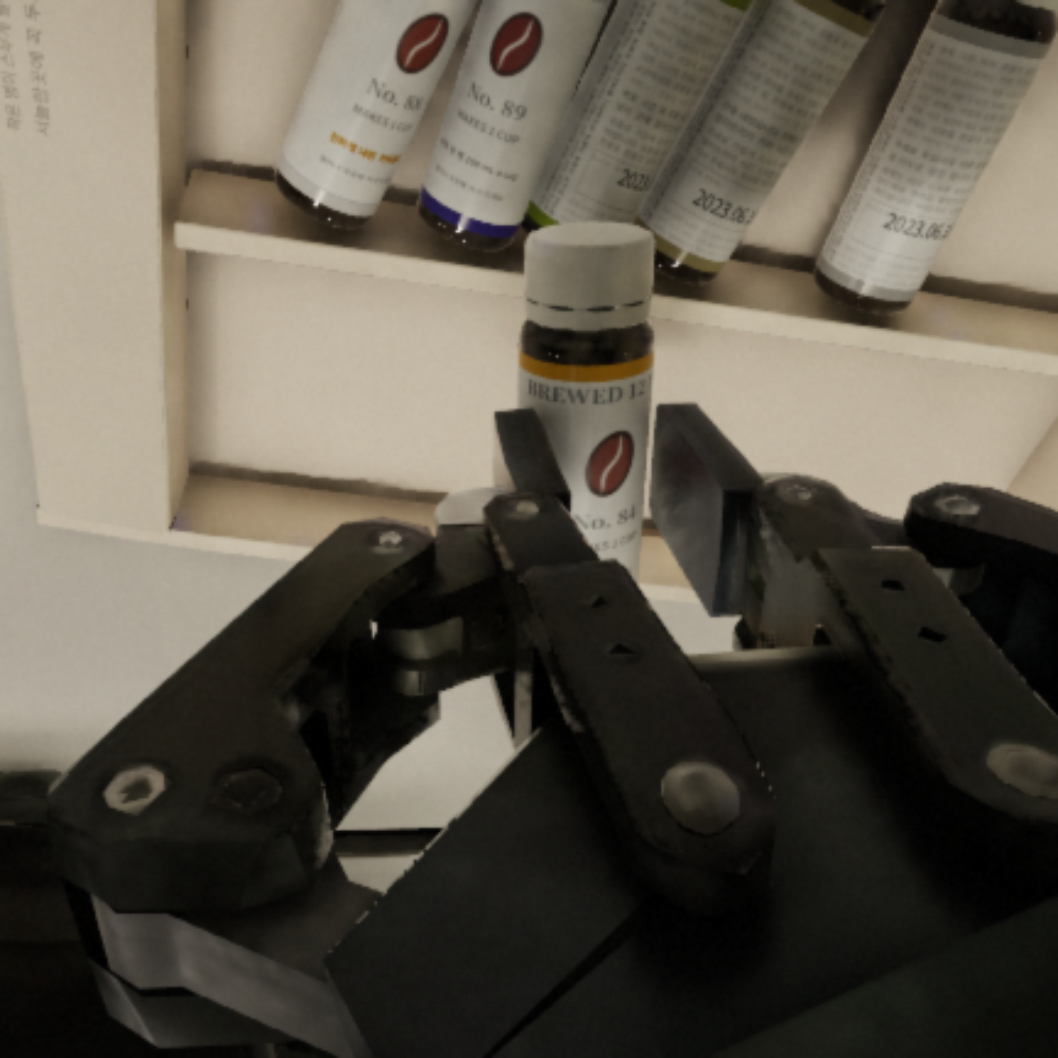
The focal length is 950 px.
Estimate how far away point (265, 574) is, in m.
0.30
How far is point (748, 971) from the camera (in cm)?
6.6
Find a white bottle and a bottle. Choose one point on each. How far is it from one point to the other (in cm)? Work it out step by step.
White bottle: pixel (530, 82), depth ~ 18.5 cm
Bottle: pixel (939, 167), depth ~ 19.7 cm
Gap in the image plane ~ 8.8 cm
Depth gap = 19.7 - 18.5 = 1.2 cm
Straight-line distance = sqrt(gap in the image plane**2 + depth gap**2) = sqrt(8.8**2 + 1.2**2) = 8.9 cm
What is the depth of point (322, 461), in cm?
27.2
